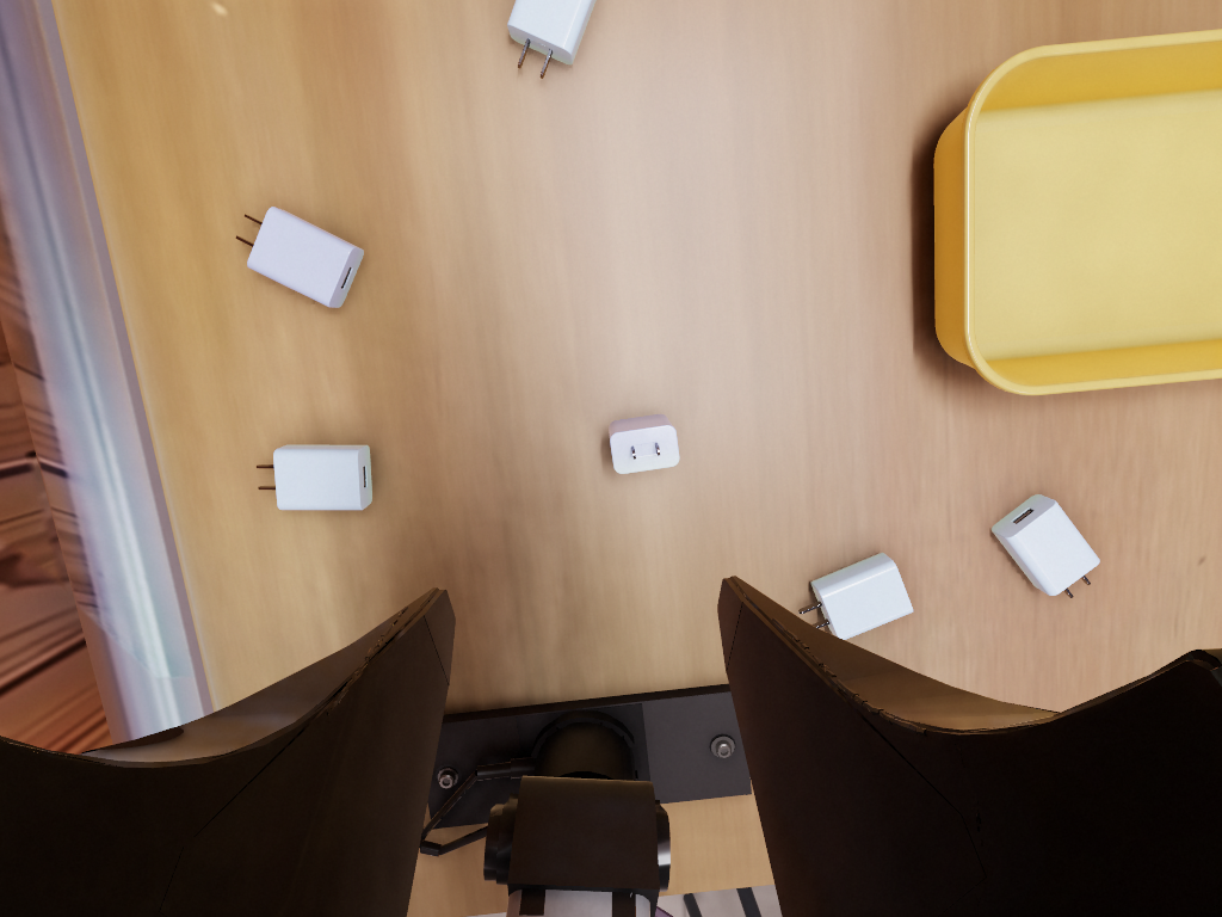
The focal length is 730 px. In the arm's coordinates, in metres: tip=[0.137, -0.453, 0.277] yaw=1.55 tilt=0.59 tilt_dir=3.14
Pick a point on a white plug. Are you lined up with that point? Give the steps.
White plug: pixel (1035, 528)
Spot straight below the gripper: (594, 404)
Offset right in the picture ~ 0.257 m
Offset up in the picture ~ -0.077 m
Picture right, in the arm's axes = (cos(yaw), sin(yaw)) = (cos(1.55), sin(1.55)) = (0.021, 1.000)
Picture up, in the arm's axes = (-sin(yaw), cos(yaw)) = (-1.000, 0.021)
Move = offset right * picture right + offset up * picture up = 0.257 * (0.021, 1.000) + (-0.077) * (-1.000, 0.021) = (0.082, 0.255) m
Target = tip + move = (0.137, -0.453) + (0.082, 0.255) = (0.219, -0.198) m
Length of the move = sqrt(0.082**2 + 0.255**2) = 0.268 m
Lined up (within 0.02 m)? 0.268 >= 0.02, so no
